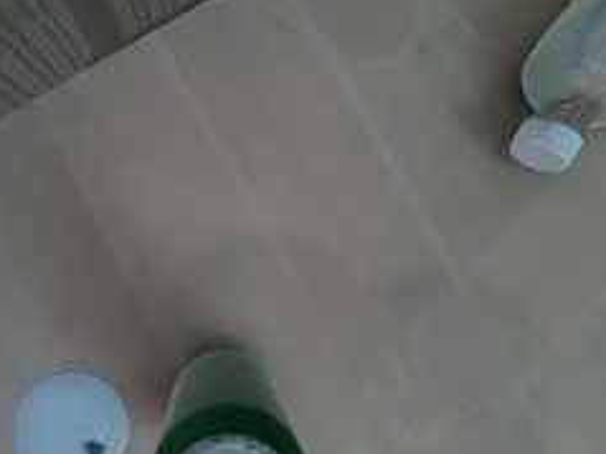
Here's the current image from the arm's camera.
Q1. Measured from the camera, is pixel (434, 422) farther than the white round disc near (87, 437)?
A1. Yes.

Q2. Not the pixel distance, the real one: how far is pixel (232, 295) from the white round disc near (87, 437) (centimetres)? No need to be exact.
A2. 13 cm.

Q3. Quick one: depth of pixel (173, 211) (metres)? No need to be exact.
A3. 0.27 m.

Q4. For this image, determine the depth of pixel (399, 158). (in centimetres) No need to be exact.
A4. 30 cm.

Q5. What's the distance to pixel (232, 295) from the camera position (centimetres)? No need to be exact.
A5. 28 cm.

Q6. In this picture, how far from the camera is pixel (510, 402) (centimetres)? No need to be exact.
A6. 31 cm.

